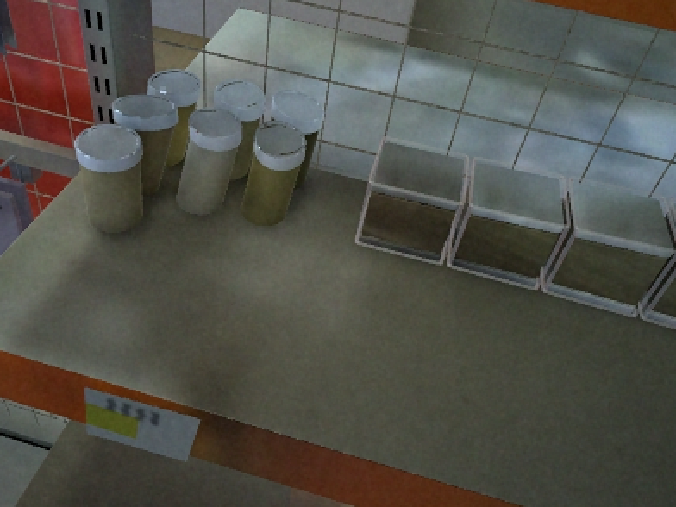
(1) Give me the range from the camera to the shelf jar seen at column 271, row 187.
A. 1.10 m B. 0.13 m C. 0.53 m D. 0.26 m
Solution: C
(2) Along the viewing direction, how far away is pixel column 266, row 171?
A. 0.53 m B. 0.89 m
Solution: A
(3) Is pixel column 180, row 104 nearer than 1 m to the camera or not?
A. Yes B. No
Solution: A
